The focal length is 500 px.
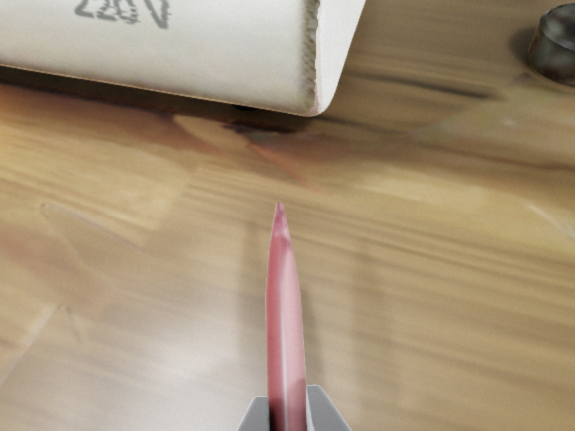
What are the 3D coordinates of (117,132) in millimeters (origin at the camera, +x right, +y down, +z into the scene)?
(-75, -37, 218)

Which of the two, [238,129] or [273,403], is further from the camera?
[238,129]

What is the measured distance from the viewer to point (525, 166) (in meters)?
0.200

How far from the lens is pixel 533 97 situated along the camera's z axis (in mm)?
225

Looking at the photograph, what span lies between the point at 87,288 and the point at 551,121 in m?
0.196

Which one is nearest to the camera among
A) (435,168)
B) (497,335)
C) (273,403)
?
(273,403)

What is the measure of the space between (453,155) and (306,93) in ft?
0.229

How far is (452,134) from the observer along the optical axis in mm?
212

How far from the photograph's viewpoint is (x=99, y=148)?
0.212 metres

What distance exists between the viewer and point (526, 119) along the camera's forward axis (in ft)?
0.710

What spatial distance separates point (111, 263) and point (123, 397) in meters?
0.049

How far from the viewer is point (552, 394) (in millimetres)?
145

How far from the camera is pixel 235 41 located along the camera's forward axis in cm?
16.2

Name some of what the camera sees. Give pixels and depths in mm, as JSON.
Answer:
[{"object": "dark red pen", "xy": [282, 300], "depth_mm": 124}]

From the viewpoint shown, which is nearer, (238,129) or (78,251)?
(78,251)

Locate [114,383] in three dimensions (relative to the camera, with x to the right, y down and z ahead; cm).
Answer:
(-5.2, 5.0, 14.8)

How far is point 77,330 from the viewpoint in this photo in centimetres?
15.9

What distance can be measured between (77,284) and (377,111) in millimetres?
142
